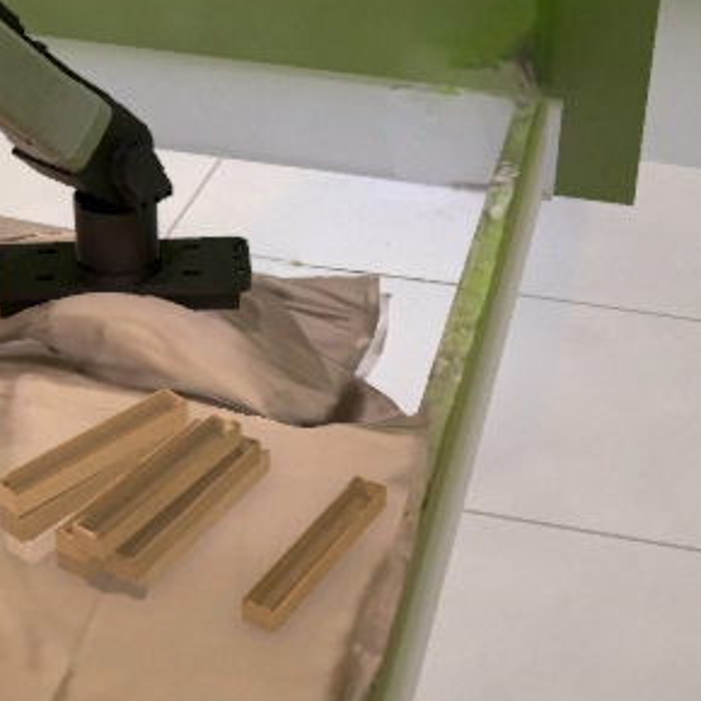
- What's the distance to point (68, 78) from the camera position? [meters] Format: JSON
- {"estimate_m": 1.112}
- Estimate how far from the lens point (329, 554) is. [meters] Format: JSON
- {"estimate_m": 0.982}
- Work out how far point (61, 165) is from the camera's viewpoint. [meters] Format: JSON
- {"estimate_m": 1.138}
- What distance separates point (61, 165) from point (226, 496)? [meters] Format: JSON
- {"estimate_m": 0.273}
- Give me the range from the camera to point (61, 542). [meters] Format: JSON
- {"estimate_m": 0.969}
